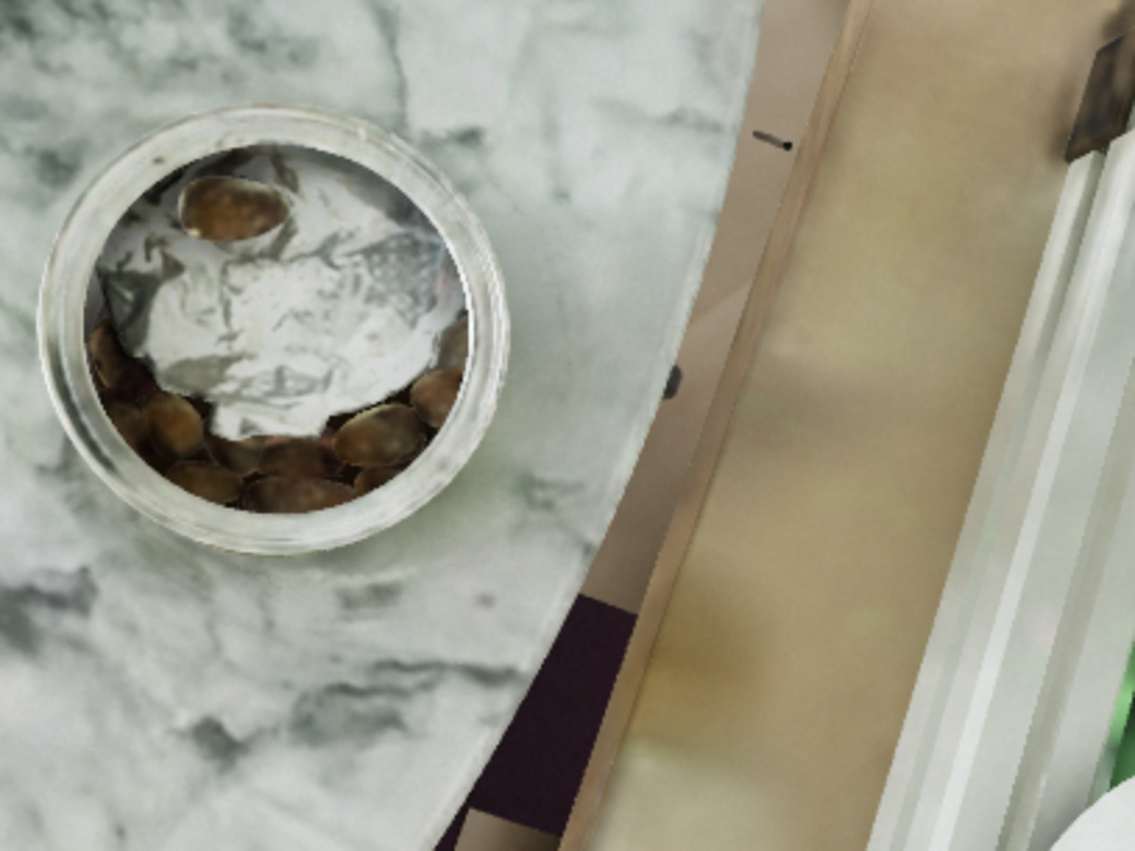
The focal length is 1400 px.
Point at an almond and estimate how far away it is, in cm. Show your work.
Position in the image: (232, 205)
Edge pixels: (178, 209), (289, 209)
Size in pixels = 289 − 178 = 111 px
True size ≈ 2.1 cm
Distance from the camera = focal length × true size / size in pixels = 1400 × 2.1 / 111 = 26.5 cm
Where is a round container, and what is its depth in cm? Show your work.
Position in the image: (230, 341)
Edge pixels: (108, 163), (437, 492)
Size in pixels = √((437 − 108)² + (492 − 163)²) = 465 px
True size ≈ 8.4 cm
Distance from the camera = focal length × true size / size in pixels = 1400 × 8.4 / 465 = 25.3 cm
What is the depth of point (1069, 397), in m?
0.356
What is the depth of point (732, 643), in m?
0.364
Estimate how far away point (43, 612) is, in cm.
29.8
